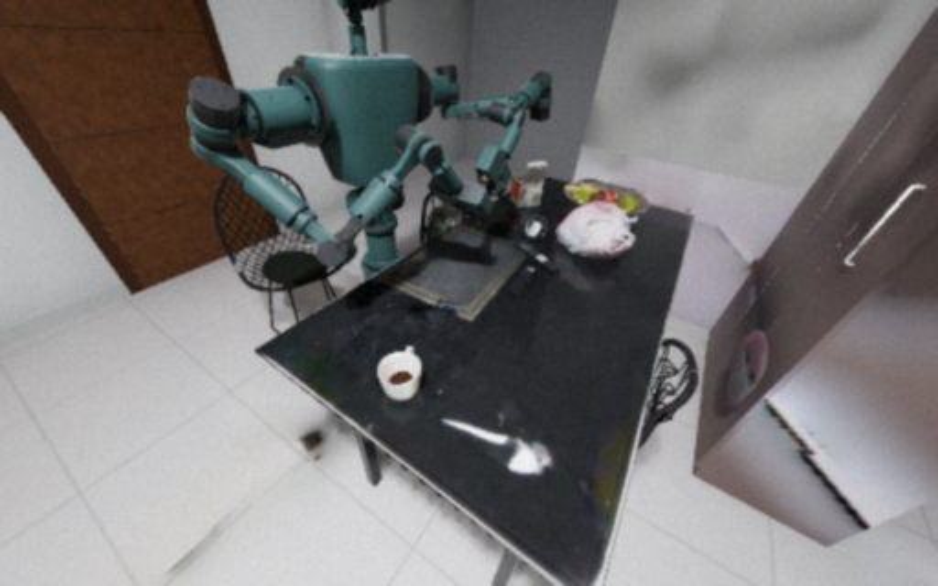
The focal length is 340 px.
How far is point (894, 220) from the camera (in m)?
0.818
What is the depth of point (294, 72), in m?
0.741
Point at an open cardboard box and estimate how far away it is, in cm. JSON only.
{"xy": [530, 187], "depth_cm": 146.4}
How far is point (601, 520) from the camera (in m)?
0.549
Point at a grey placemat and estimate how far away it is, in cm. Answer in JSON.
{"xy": [477, 275], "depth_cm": 106.6}
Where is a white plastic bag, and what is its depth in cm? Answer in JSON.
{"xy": [583, 227], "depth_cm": 114.6}
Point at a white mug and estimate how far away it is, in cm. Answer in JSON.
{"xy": [392, 379], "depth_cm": 72.7}
